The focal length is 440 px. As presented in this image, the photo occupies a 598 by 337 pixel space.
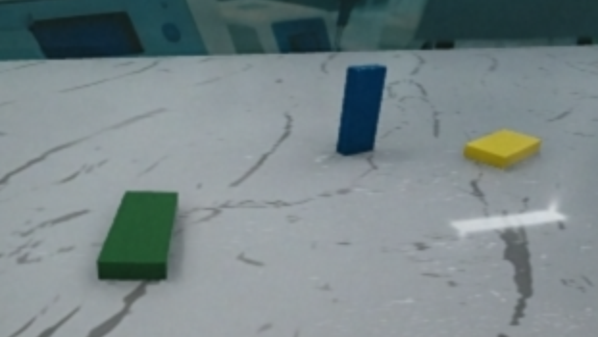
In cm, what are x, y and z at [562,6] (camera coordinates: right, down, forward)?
(48.4, -30.6, 90.9)

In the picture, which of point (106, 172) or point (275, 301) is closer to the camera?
point (275, 301)

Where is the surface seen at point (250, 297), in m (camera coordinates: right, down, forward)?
(-0.014, 0.036, 0.124)

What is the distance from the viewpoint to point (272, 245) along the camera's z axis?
0.15 metres

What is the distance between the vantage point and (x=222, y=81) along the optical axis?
0.35m

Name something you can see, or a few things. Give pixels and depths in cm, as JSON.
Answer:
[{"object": "yellow domino", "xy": [512, 143], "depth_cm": 24.7}, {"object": "blue domino", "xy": [366, 77], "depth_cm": 21.4}, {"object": "green domino", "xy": [150, 220], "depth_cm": 14.1}]

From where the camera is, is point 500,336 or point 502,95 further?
point 502,95

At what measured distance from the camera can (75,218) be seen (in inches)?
5.88

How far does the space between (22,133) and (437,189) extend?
0.678ft

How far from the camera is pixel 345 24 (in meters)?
0.72

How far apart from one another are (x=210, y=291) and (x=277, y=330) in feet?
0.07

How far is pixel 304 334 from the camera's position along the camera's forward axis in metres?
0.12

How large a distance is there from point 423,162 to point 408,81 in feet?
0.62

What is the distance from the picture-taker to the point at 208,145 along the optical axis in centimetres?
22.5

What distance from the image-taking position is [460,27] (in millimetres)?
815

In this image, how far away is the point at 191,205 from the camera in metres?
0.17

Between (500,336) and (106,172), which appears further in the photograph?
(106,172)
